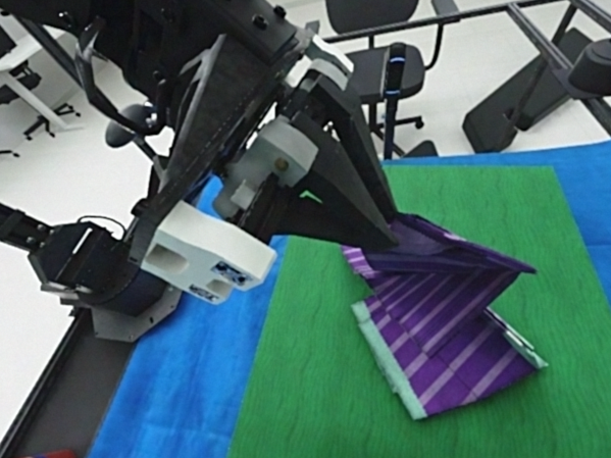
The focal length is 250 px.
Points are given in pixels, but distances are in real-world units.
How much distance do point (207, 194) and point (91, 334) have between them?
1.183 feet

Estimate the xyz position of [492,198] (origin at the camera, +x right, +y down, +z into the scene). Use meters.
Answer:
(0.281, -0.049, 0.385)

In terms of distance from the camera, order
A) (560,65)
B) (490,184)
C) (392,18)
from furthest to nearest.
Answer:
(392,18) → (560,65) → (490,184)

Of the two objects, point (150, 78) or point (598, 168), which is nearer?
point (150, 78)

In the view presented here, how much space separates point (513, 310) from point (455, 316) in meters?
0.207

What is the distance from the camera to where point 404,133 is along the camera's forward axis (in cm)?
162.8

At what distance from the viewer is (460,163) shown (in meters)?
0.530

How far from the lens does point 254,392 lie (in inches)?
12.62

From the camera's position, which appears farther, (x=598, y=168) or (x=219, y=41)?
(x=598, y=168)

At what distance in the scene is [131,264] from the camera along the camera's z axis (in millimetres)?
433

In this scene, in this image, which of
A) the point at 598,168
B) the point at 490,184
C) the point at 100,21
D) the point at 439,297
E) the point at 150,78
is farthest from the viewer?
the point at 598,168

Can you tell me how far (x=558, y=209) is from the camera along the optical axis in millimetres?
356

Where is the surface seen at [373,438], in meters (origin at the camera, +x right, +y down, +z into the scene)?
(0.069, 0.213, 0.278)

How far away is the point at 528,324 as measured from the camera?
0.981ft

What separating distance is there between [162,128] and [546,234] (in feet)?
1.486

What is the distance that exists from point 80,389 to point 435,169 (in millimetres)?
726

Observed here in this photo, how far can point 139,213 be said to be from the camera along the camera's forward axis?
62 mm

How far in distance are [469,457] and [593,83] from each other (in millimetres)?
726

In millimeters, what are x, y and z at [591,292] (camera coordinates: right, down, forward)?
(327, 70, 302)

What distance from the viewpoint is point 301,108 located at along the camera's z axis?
121mm

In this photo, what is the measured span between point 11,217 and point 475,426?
589 mm

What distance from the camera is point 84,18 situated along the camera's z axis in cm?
7.3
